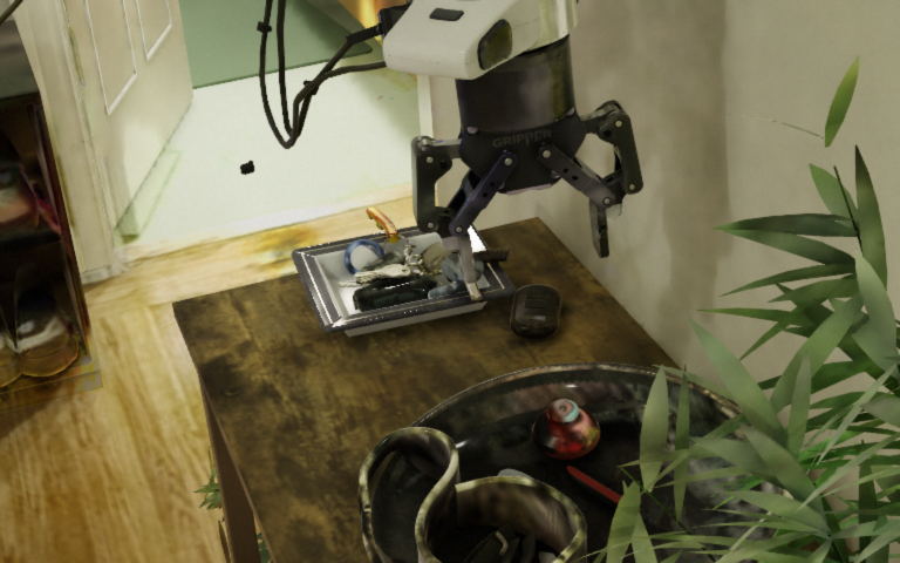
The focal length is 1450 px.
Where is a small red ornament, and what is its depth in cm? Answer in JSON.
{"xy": [579, 438], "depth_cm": 100.6}
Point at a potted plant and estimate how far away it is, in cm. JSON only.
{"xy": [873, 346], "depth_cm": 39.3}
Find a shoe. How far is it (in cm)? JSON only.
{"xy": [38, 297], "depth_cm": 249.9}
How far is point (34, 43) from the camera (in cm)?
260.9
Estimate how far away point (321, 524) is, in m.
0.991
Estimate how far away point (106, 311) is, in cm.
272.1
